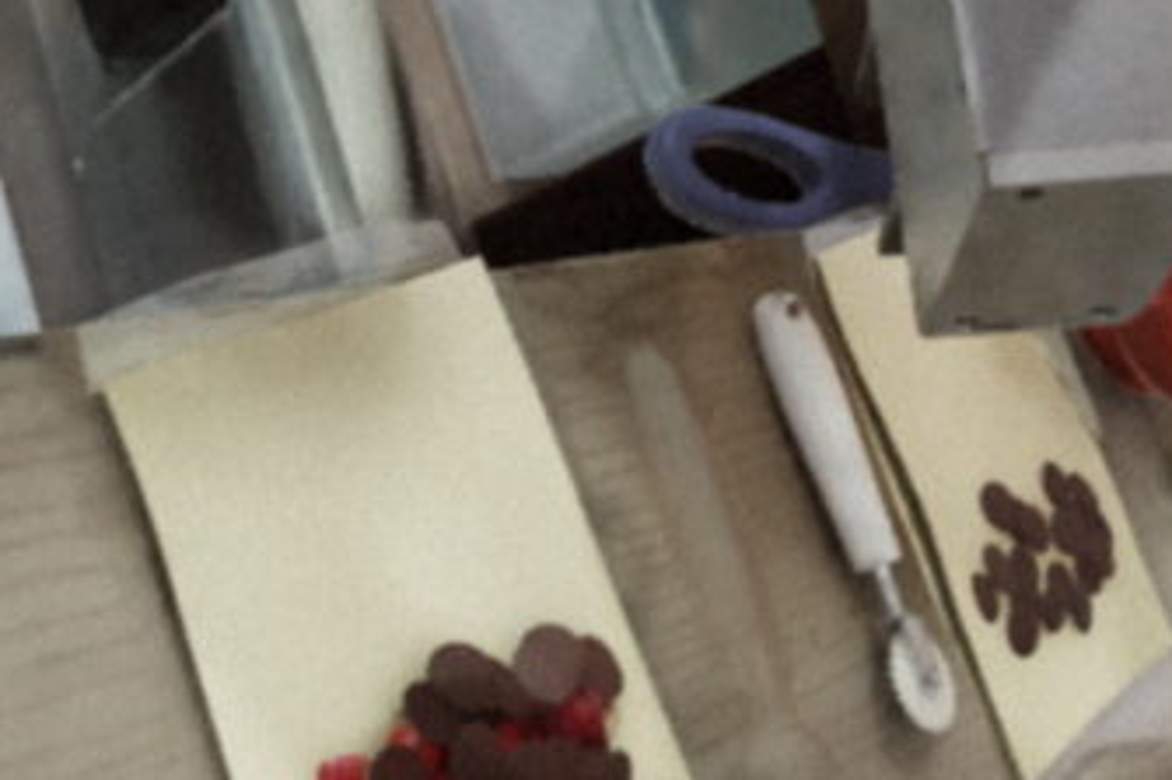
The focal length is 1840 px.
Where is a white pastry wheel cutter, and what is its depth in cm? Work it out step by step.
Location: (869, 540)
Edge pixels: (769, 293), (939, 730)
Size in the image = sqrt((939 - 769)^2 + (730 - 293)^2) = 469 px
True size: about 17.5 cm
Distance = focal length * true size / size in the image = 1840 * 17.5 / 469 = 68.7 cm
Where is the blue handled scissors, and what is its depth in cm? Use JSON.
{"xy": [711, 208], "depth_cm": 45.7}
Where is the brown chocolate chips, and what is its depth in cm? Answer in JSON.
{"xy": [554, 669], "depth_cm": 56.7}
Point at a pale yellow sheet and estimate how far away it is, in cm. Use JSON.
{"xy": [935, 424], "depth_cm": 79.3}
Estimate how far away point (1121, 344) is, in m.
0.89
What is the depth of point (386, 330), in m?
0.59
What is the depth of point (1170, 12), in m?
0.31
